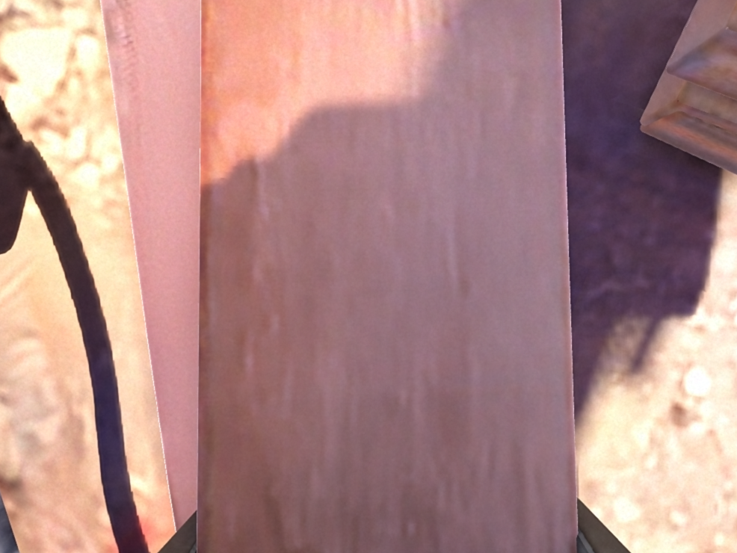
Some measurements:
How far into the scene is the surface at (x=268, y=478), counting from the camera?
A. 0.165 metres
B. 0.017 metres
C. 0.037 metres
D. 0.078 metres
D.
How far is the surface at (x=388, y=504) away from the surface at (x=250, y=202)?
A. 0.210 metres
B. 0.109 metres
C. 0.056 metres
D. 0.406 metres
C.
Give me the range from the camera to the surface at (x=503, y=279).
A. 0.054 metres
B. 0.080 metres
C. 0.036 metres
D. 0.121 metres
B.
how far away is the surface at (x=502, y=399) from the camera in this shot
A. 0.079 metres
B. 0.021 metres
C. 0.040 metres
A.
